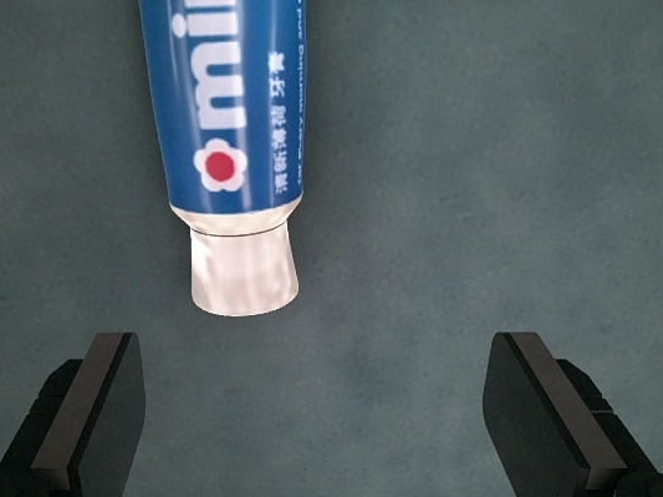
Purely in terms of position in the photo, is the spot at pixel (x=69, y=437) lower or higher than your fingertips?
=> lower
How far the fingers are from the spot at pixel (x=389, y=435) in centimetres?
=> 12.7 centimeters
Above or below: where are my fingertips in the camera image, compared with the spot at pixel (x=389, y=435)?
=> above
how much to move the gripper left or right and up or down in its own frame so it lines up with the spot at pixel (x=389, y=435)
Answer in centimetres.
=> right 3.4 centimeters, down 9.1 centimeters
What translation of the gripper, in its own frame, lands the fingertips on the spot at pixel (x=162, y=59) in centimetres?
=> left 3.5 centimeters, up 5.1 centimeters, forward 5.3 centimeters
